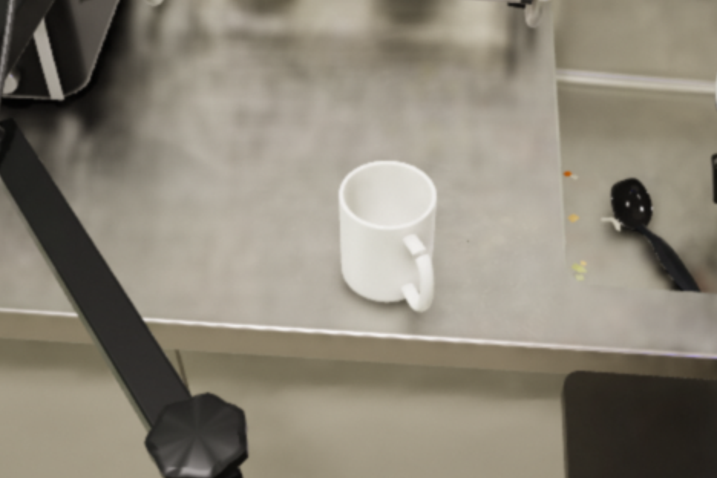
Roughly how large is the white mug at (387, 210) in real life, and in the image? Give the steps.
Real size ≈ 12.7 cm
Endpoints: (387, 161), (387, 301)
Size in the image = 301 − 161 = 140 px
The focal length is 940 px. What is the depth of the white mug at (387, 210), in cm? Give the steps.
Depth = focal length × real size / size in the image = 940 × 12.7 / 140 = 85.3 cm
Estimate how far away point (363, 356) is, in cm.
86.5
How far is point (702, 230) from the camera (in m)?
1.20
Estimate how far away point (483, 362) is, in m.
0.87
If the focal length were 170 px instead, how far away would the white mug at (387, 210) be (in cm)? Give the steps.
Depth = focal length × real size / size in the image = 170 × 12.7 / 140 = 15.4 cm
